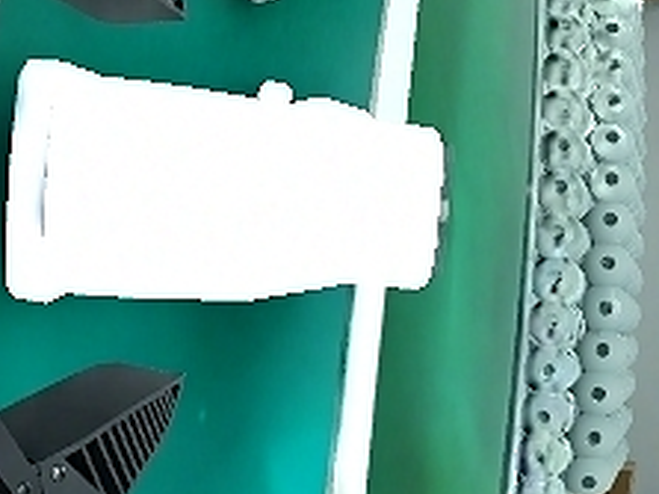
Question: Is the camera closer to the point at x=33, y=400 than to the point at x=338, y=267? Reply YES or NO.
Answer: YES.

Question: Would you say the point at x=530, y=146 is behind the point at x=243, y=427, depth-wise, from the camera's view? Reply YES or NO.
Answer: YES.

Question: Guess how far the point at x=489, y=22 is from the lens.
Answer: The camera is 66.7 cm from the point at x=489, y=22.

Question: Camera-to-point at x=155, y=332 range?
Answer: The camera is 28.8 cm from the point at x=155, y=332.

